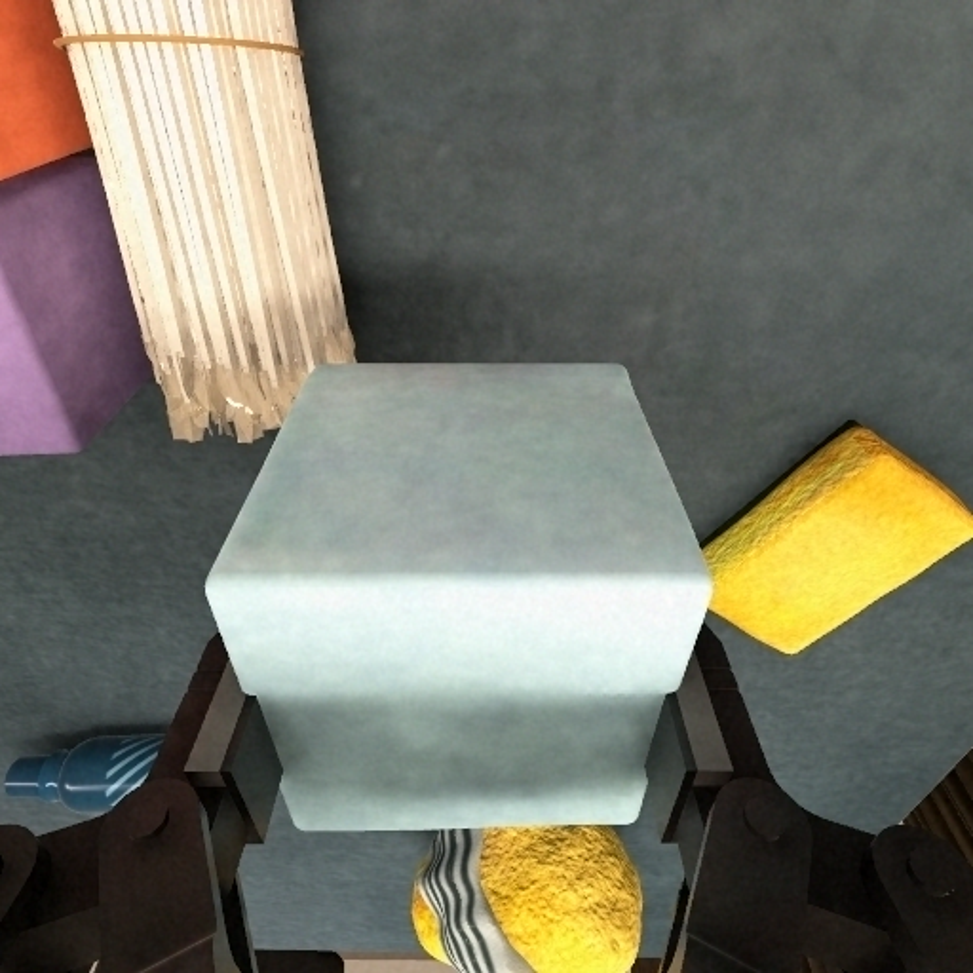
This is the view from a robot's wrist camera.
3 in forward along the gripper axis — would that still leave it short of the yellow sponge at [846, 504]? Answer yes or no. Yes
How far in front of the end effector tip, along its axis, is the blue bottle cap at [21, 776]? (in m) 0.119 m
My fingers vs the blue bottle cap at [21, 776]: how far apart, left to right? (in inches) Left by 11.0 in
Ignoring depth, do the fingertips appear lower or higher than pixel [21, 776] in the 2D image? Higher
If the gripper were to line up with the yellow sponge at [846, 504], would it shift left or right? Right
